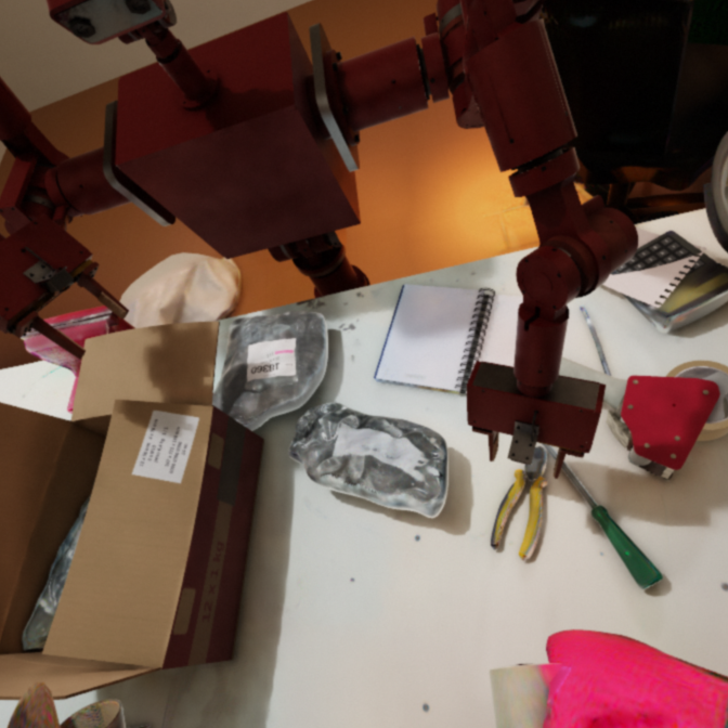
In this image, the depth of the surface at (278, 659) is roughly 71.2 cm.
Comparing how far the surface at (701, 64) and the surface at (446, 546) are from the camera, the nearer is the surface at (446, 546).
The real-world distance between the surface at (446, 546) and the brown cardboard box located at (13, 522) is approximately 63.8 cm.
The vector from the surface at (278, 659) to the surface at (83, 558) has a length of 30.9 cm.
From the viewpoint of this photo, the brown cardboard box located at (13, 522) is 72.1 cm away.
The distance from the surface at (144, 536) to the surface at (597, 571) is 59.7 cm.
The picture puts the surface at (597, 571) at a depth of 64.4 cm.
